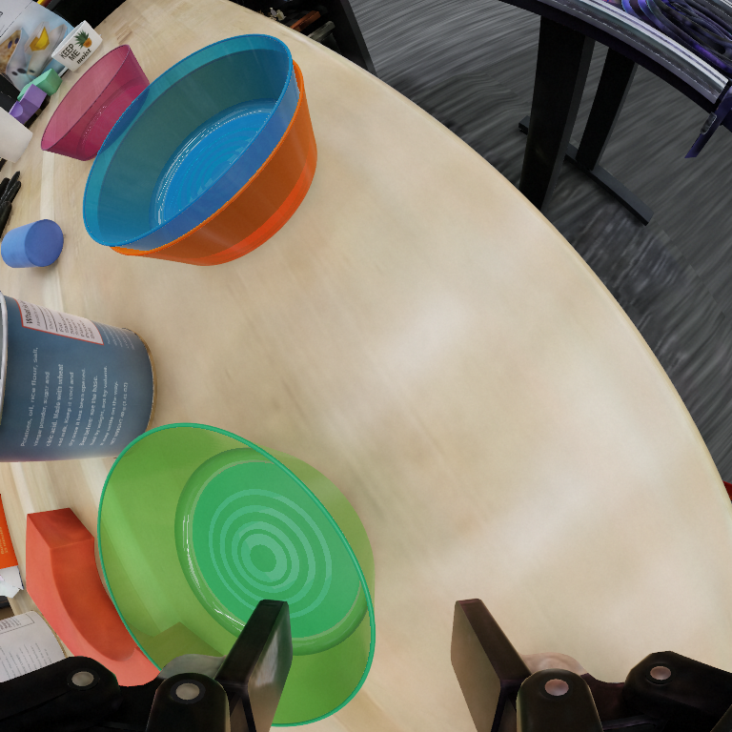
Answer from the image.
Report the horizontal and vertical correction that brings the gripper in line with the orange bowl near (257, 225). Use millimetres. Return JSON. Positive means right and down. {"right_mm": -46, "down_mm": -134}
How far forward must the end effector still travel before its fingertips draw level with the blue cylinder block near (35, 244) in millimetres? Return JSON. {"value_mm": 95}
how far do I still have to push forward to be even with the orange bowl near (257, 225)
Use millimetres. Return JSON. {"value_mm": 44}
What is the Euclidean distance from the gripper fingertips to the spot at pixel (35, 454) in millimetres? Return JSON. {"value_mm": 149}
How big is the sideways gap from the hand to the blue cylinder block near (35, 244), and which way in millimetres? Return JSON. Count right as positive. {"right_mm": -260}
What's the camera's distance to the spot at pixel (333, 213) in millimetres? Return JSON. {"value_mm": 157}
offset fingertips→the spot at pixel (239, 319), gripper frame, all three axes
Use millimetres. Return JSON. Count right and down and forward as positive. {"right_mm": -59, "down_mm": -99, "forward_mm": 69}
